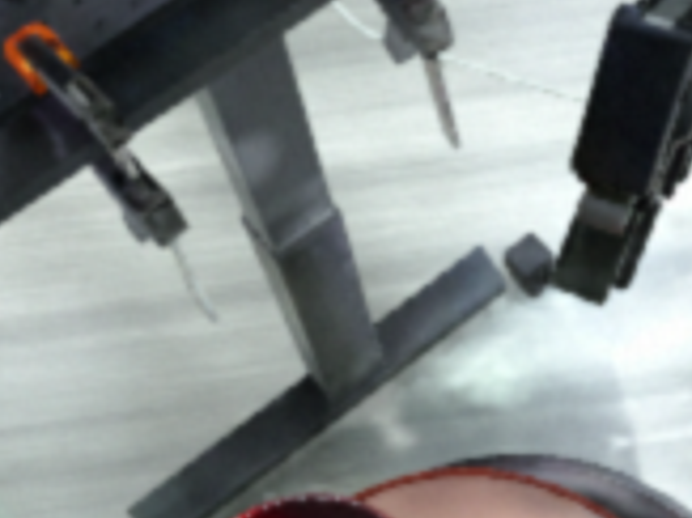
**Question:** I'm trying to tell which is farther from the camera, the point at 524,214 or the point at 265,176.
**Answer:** The point at 524,214

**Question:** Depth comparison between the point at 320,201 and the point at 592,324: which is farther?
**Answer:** The point at 592,324

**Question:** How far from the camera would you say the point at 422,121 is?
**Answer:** ~1.65 m

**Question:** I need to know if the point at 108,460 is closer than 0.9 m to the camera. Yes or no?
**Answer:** No

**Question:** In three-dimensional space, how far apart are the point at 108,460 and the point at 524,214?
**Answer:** ~0.60 m

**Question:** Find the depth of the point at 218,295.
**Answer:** ~1.57 m

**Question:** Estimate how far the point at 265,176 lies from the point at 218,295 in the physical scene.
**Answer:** ~0.62 m

